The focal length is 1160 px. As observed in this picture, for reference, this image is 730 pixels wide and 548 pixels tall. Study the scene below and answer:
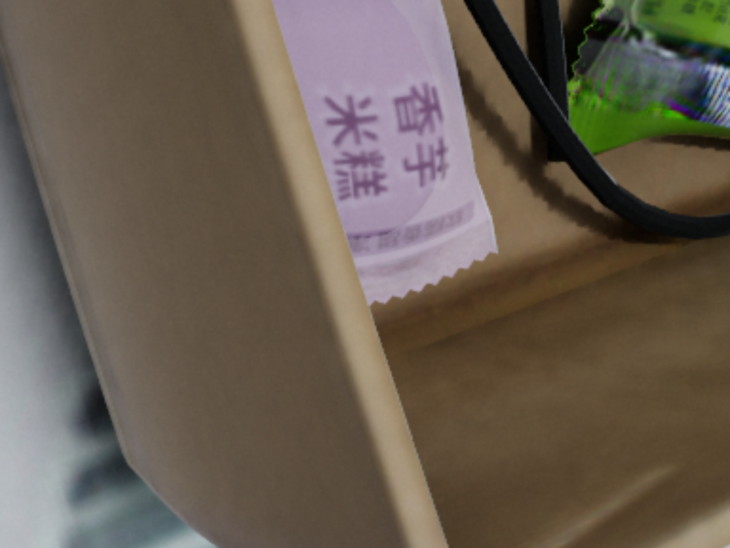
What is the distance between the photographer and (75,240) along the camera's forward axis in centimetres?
13.9

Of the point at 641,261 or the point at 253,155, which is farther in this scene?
the point at 641,261

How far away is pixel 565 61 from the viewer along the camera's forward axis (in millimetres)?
171

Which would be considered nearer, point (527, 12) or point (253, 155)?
point (253, 155)

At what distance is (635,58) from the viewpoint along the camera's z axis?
17.0 cm

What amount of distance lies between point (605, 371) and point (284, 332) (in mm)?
59

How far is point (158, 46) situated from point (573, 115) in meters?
0.097

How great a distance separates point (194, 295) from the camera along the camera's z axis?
0.099 metres

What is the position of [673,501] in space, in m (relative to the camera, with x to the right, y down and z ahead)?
(0.024, 0.018, 0.090)

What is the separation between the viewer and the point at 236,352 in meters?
0.094

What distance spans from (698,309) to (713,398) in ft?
0.121

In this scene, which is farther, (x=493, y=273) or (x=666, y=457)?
(x=493, y=273)

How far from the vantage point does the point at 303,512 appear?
0.303 ft

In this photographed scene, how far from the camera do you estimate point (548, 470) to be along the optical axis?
0.106 m

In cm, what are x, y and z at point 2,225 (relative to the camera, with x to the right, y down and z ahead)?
(-4.6, -0.6, 15.6)

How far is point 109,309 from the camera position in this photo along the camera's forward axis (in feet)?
0.430

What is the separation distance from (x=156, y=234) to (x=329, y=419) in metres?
0.031

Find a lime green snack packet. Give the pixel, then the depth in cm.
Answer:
(723,65), 16.8 cm
